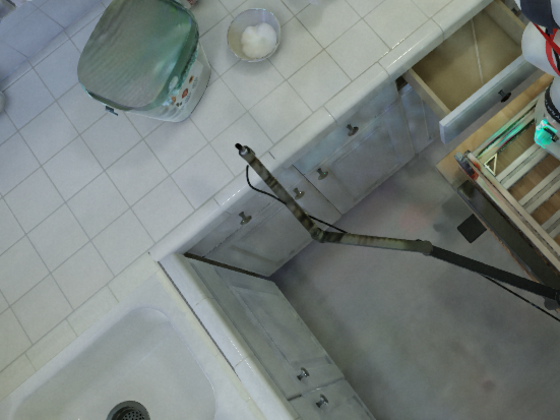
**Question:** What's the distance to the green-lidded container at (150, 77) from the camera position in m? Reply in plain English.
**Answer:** The green-lidded container at (150, 77) sits about 1.41 m away.

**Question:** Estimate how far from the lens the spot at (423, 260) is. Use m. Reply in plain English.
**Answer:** Roughly 2.35 m.

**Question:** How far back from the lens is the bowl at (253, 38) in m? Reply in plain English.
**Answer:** 1.59 m or so.

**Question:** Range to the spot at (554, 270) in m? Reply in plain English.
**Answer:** The depth is 1.48 m.

